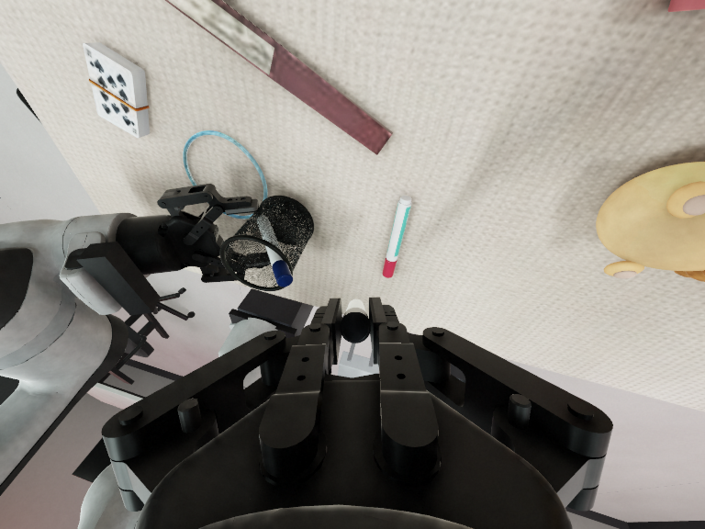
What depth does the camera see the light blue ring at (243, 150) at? 32.9 centimeters
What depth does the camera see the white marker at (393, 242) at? 35.2 centimeters
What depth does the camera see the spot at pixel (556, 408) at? 6.7 centimeters
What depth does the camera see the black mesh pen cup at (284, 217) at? 32.1 centimeters
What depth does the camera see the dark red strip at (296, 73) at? 25.3 centimeters
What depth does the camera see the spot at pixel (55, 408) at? 29.7 centimeters
